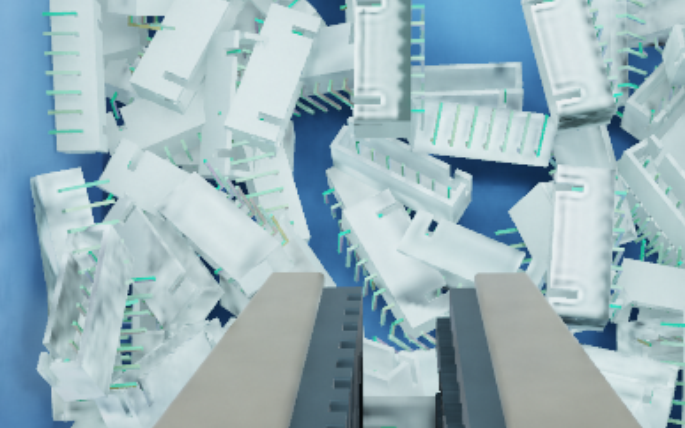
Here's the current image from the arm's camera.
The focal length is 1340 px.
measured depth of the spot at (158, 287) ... 18 centimetres
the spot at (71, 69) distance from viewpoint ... 18 centimetres
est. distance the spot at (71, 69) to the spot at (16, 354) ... 4 centimetres
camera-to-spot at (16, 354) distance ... 16 centimetres
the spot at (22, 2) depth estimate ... 17 centimetres
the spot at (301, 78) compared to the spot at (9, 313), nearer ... the spot at (9, 313)
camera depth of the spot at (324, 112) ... 20 centimetres
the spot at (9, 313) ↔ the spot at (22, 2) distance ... 4 centimetres
